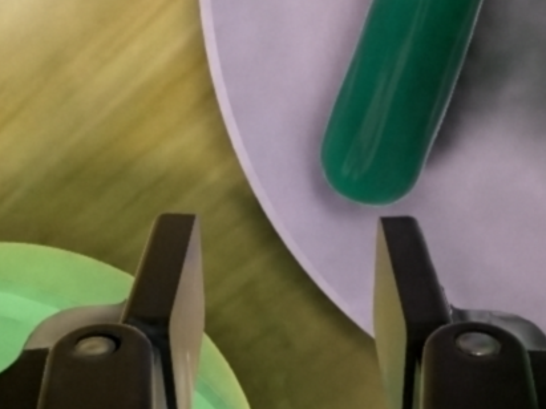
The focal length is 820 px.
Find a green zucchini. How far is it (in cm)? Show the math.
Position in the image: (431, 28)
Edges: (346, 69), (447, 105)
Apparent span = √((447 − 346)² + (105 − 69)²) = 107 px
Physical span ≈ 2.3 cm
Distance from the camera = focal length × physical span ÷ apparent span = 820 × 2.3 ÷ 107 = 17.6 cm
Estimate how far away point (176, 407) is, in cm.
10.7
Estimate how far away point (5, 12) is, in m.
0.202
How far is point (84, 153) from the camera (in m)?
0.218
